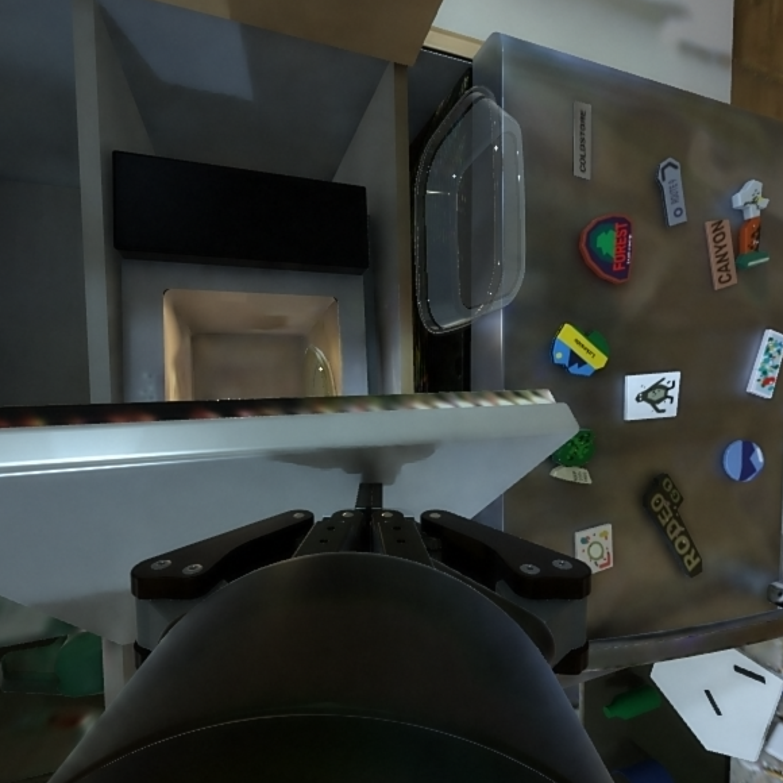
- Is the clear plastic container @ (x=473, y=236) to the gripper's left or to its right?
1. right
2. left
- 1. right
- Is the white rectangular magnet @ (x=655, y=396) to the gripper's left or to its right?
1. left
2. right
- 2. right
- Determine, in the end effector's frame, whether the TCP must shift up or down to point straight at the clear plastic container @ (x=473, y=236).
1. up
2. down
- 1. up
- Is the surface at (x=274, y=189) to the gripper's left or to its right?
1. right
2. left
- 2. left
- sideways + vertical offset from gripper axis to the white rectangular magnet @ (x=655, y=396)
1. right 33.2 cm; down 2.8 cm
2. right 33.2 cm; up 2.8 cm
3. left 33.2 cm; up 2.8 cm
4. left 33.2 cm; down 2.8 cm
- 2. right 33.2 cm; up 2.8 cm
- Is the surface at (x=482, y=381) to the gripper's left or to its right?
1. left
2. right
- 2. right
